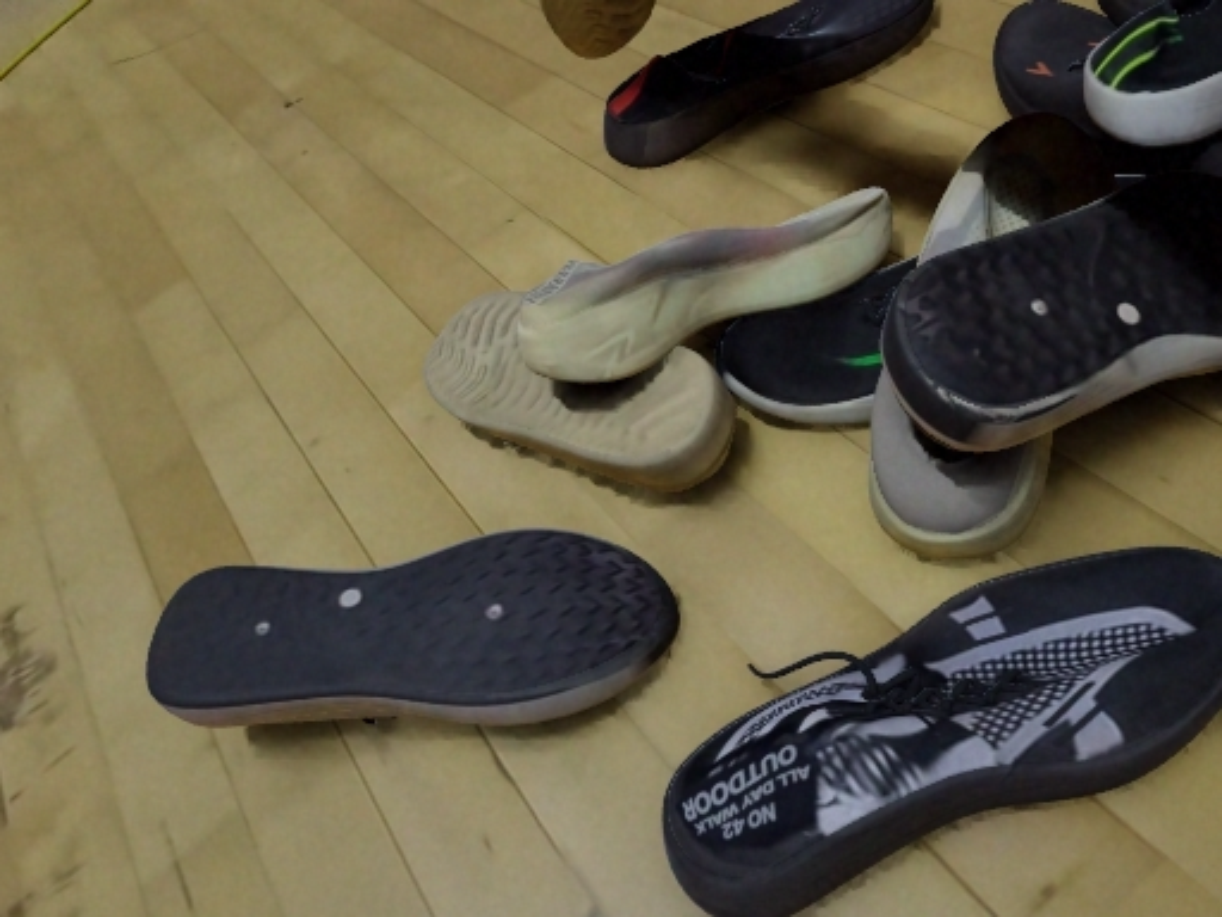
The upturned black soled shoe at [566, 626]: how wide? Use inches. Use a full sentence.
The real width of the upturned black soled shoe at [566, 626] is roughly 3 in.
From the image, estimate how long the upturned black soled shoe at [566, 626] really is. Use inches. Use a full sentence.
End to end, the upturned black soled shoe at [566, 626] spans about 10 in.
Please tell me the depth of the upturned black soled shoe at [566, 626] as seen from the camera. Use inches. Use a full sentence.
Relative to the camera, the upturned black soled shoe at [566, 626] sits at a depth of 19 in.
